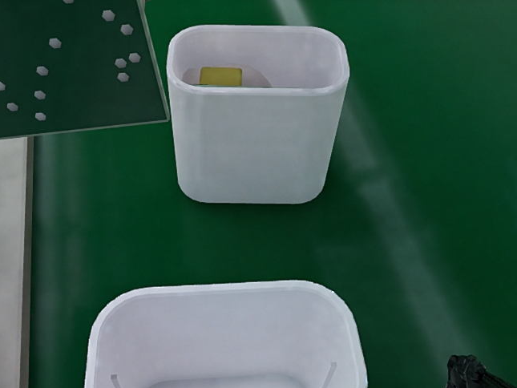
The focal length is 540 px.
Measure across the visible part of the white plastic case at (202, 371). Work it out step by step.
Actual size ≈ 4.4 cm
Endpoints: (86, 371), (366, 371)
Size in pixels = 366 − 86 = 280 px
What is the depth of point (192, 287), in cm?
9.4
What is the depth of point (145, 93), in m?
0.07
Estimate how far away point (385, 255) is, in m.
0.15
